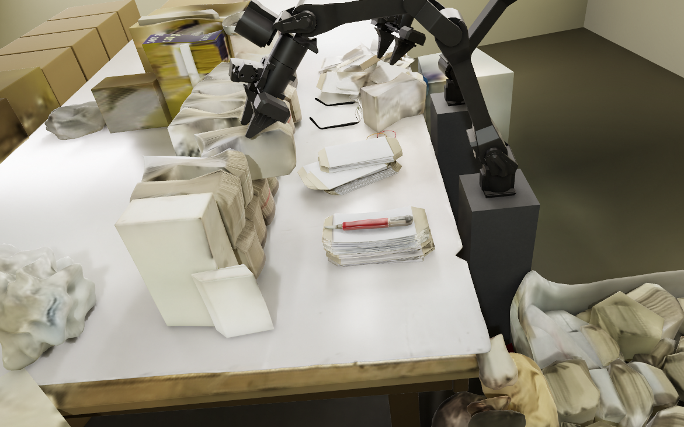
Of the small white block at 243,314 and the spot at pixel 622,267, the one sitting further away is the spot at pixel 622,267.
Of the tall white block at 167,233 and the spot at pixel 228,70, the more remote from the camera is the spot at pixel 228,70.
Seen from the camera, of the spot at pixel 658,266 and the crumpled plastic bag at 25,308 the further one is the spot at pixel 658,266.
